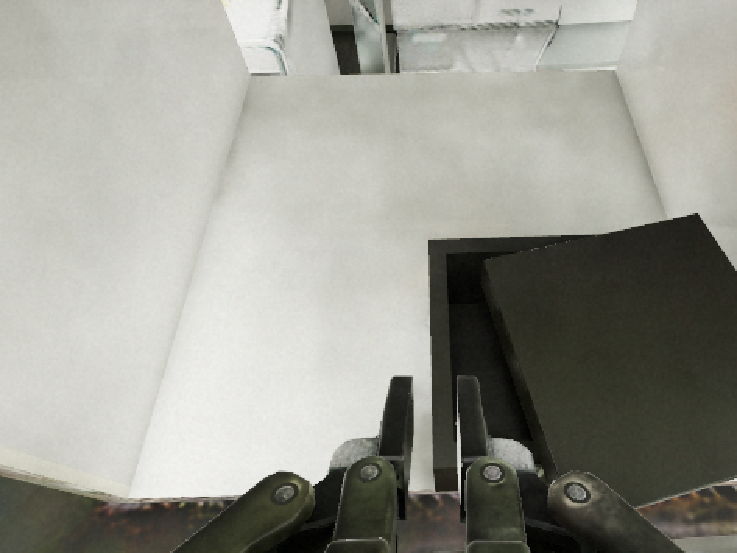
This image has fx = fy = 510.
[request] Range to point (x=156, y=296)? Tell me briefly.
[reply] Point (x=156, y=296) sits about 278 mm away.
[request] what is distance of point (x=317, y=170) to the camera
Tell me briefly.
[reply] It's 345 mm away.
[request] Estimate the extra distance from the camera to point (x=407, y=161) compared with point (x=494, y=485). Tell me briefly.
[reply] by 221 mm
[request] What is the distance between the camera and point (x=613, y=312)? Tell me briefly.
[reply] 186 mm from the camera.
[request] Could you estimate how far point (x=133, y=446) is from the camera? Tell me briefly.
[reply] 262 mm from the camera.
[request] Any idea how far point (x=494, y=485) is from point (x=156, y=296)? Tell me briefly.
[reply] The distance is about 212 mm.
